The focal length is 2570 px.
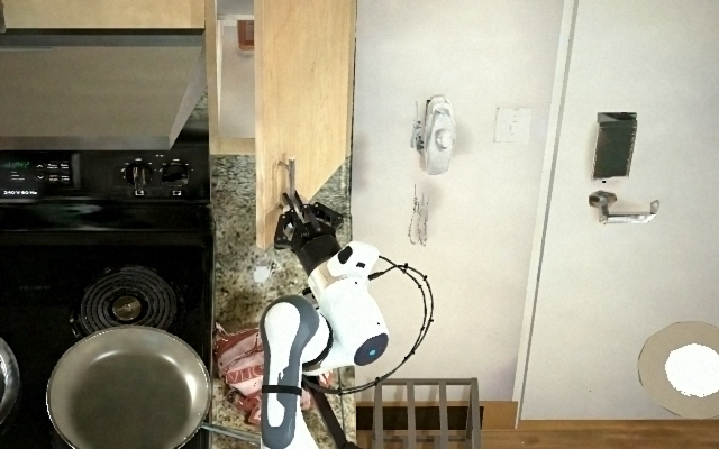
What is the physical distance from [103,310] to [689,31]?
1.274 m

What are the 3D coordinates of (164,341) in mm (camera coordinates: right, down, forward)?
(-381, 230, 5033)

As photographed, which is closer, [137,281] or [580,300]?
[137,281]

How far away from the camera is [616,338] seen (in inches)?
226.66

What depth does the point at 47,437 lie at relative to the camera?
16.268 ft

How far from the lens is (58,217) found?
17.023ft

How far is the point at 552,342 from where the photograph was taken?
18.923 feet

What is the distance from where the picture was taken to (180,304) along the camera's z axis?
514.1 cm

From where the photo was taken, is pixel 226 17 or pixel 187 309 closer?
pixel 226 17

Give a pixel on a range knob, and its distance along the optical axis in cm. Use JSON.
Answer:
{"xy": [140, 172], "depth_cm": 503.5}

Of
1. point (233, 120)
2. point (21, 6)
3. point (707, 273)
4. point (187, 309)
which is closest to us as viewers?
point (21, 6)

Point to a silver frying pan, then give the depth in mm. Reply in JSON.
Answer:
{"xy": [165, 397], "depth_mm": 4990}

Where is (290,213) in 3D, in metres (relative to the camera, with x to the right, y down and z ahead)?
(-0.120, -0.018, 4.458)

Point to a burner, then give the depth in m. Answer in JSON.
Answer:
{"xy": [129, 307], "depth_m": 5.120}

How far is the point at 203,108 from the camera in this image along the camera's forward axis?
16.549ft

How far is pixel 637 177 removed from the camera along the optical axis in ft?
17.305

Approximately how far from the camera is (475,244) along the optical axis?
17.911ft

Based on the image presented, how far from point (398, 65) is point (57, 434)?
3.181 feet

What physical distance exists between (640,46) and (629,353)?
1078mm

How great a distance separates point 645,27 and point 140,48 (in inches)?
40.91
